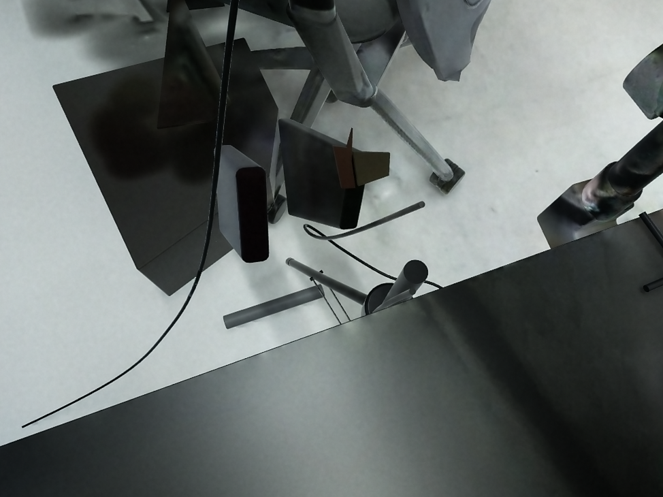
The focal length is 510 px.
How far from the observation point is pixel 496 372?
295 mm

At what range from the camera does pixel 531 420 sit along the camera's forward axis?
288 mm

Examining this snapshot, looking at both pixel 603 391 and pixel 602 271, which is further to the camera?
pixel 602 271

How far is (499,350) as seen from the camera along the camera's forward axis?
0.300 m

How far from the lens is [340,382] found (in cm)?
29.1

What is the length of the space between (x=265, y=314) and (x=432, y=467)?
0.755 metres

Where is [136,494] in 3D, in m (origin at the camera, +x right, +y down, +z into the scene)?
(-0.103, 0.130, 0.270)

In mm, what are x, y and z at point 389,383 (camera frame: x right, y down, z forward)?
(33, 77, 292)

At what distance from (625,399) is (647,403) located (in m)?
0.013

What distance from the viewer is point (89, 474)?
0.892 feet

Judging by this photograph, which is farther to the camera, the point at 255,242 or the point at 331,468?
the point at 255,242

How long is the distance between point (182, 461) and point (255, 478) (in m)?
0.040

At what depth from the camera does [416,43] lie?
65.7 centimetres

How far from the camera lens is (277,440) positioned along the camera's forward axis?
0.280 m

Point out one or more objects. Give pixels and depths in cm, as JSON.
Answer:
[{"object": "black box", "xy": [250, 190], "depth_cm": 49.6}, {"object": "dark rectangular box", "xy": [310, 182], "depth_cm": 70.4}]

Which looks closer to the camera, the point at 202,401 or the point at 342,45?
the point at 202,401

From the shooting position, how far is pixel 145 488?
0.271 meters

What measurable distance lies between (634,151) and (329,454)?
23.7cm
